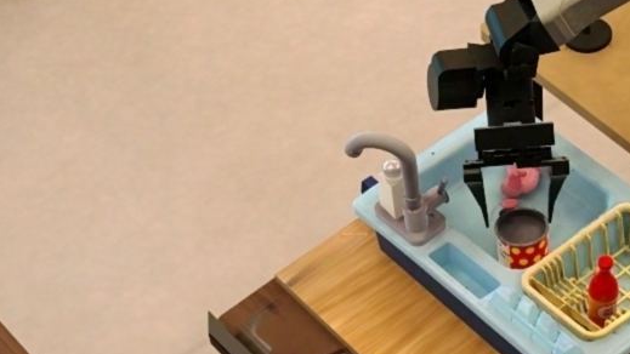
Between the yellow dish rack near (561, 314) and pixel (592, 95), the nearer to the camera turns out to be the yellow dish rack near (561, 314).
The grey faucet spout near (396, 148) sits 189 cm from the camera.
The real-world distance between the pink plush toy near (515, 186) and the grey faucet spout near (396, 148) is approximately 25 cm.
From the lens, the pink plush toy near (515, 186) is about 207 cm away.
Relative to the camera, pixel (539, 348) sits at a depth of 186 cm.
